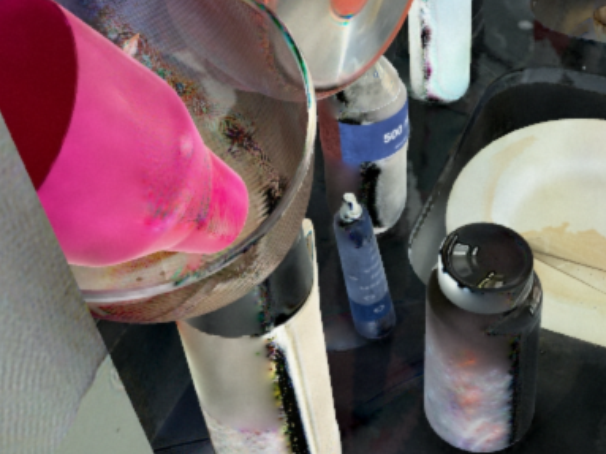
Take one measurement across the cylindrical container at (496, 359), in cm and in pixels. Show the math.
Real size ≈ 7.3 cm
Edge pixels: (425, 355), (537, 362)
Size in the image = sqrt((537 - 425)^2 + (362 - 355)^2) = 112 px
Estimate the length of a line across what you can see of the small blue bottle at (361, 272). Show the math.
Real size ≈ 2.9 cm
Edge pixels: (345, 277), (382, 267)
Size in the image = sqrt((382 - 345)^2 + (277 - 267)^2) = 38 px
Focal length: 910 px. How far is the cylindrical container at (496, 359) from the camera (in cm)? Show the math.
Distance from the camera = focal length * real size / size in the image = 910 * 7.3 / 112 = 59.3 cm
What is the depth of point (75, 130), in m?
0.30
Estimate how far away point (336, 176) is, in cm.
73.9
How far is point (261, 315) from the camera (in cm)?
46.3
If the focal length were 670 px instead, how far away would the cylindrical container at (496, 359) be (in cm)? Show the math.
Distance from the camera = focal length * real size / size in the image = 670 * 7.3 / 112 = 43.7 cm
